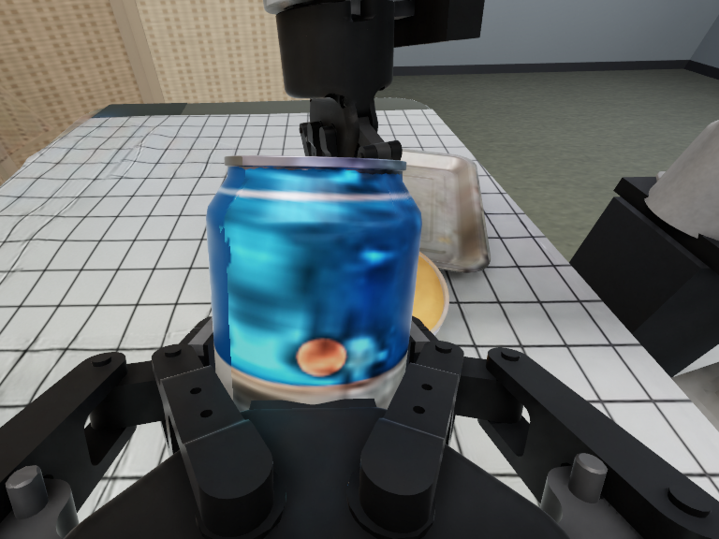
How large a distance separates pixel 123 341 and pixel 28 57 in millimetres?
906

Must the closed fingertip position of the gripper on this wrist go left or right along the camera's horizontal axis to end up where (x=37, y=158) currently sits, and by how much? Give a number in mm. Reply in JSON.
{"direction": "left", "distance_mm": 488}

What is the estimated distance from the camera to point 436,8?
0.21 m

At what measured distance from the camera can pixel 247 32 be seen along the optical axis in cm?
89.0

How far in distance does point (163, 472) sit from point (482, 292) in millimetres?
330

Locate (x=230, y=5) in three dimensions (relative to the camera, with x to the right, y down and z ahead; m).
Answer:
(-0.333, -0.674, 0.842)

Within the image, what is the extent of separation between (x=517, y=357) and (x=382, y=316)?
0.148 feet

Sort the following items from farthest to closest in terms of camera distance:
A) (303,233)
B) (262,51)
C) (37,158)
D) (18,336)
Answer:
1. (262,51)
2. (37,158)
3. (18,336)
4. (303,233)

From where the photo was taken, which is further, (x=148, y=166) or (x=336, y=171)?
(x=148, y=166)

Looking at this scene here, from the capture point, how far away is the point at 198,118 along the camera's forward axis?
2.071ft

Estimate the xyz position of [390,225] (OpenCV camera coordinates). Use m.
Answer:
(0.007, -0.010, 0.085)

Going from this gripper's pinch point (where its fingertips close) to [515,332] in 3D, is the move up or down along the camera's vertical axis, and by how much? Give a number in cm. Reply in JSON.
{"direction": "down", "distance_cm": 3.1}

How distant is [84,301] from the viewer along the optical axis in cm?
29.7

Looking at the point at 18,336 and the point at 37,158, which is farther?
the point at 37,158

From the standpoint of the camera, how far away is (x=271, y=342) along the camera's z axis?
84 mm

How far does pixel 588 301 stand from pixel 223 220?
14.58 inches

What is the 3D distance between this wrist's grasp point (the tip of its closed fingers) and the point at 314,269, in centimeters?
7.6

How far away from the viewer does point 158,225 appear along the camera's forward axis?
0.39m

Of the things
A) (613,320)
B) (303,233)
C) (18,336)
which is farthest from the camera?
(613,320)

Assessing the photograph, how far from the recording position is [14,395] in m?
0.23

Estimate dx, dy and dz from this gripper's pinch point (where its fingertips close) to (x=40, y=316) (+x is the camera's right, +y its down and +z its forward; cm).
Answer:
(-26.9, 1.9, 13.0)

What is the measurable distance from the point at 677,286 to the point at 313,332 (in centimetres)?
50.3

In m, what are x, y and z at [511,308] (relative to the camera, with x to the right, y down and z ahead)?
(0.138, 0.037, 0.340)

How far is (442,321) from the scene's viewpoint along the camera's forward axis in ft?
0.81

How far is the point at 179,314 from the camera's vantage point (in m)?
0.30

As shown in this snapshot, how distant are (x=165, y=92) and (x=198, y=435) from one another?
45.20 inches

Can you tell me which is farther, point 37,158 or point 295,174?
point 37,158
